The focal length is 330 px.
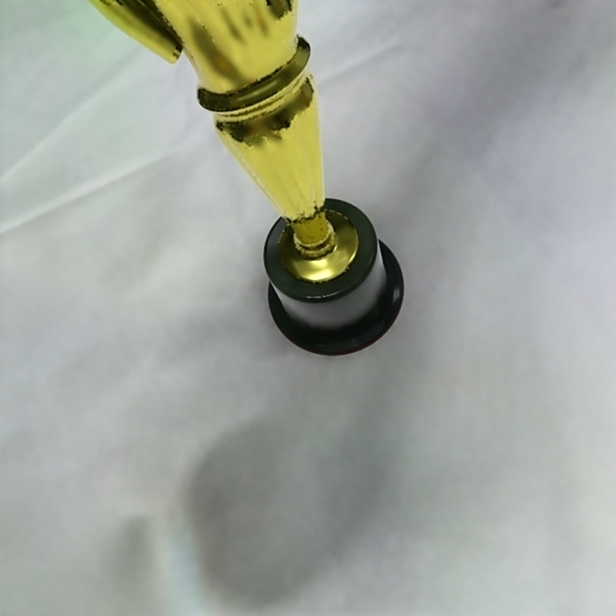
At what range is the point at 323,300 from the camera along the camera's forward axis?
8.7 centimetres

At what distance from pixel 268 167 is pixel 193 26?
0.068ft

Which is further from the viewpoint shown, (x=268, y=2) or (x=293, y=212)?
(x=293, y=212)

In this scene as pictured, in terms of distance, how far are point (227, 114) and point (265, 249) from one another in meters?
0.049

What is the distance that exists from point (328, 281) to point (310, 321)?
20 millimetres

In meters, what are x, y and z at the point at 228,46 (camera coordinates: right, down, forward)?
(-0.009, -0.031, 0.039)

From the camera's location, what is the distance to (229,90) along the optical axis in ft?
0.145

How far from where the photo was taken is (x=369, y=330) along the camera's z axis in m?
0.111

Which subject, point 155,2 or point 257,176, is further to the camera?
point 257,176

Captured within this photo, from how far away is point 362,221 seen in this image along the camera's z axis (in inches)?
3.58

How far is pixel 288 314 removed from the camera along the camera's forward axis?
11.6cm

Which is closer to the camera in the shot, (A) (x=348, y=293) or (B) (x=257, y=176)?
(B) (x=257, y=176)

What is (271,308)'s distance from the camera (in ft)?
0.400

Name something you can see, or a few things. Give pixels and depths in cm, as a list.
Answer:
- gold trophy (329, 257): 8.6 cm

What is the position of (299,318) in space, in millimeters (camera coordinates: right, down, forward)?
(-3, 3, 106)

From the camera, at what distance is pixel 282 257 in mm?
91

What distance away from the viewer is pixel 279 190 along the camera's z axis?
6.1 centimetres
